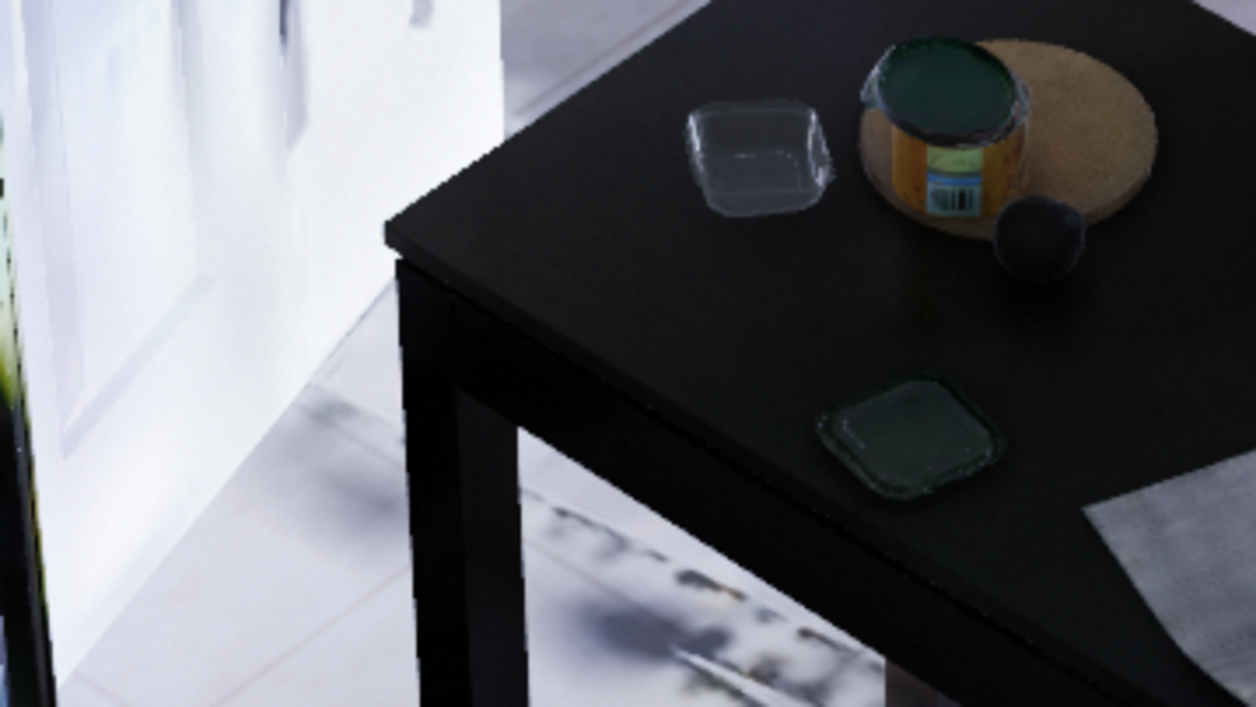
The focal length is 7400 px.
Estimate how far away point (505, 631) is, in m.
4.722
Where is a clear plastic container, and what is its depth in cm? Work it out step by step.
Position in the image: (722, 138)
Edges: (689, 161), (828, 154)
Size in pixels = sqrt((828 - 689)^2 + (161 - 154)^2) = 139 px
Physical size ≈ 8.9 cm
Depth = focal length * physical size / size in pixels = 7400 * 8.9 / 139 = 473.8 cm
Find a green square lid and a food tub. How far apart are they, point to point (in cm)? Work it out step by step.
Green square lid: at (904, 435), depth ≈ 439.2 cm
Food tub: at (932, 169), depth ≈ 451.6 cm
Offset across the image ≈ 15.6 cm
Depth offset = 451.6 - 439.2 = 12.4 cm
Total distance = sqrt(offset across the image^2 + depth offset^2) = sqrt(15.6^2 + 12.4^2) = 19.9 cm
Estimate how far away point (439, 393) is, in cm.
457.7
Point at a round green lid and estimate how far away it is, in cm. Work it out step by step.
Position in the image: (946, 71)
Edges: (874, 91), (1013, 91)
Size in pixels = 1013 - 874 = 139 px
Physical size ≈ 8.6 cm
Depth = focal length * physical size / size in pixels = 7400 * 8.6 / 139 = 457.8 cm
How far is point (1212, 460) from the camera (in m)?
4.393
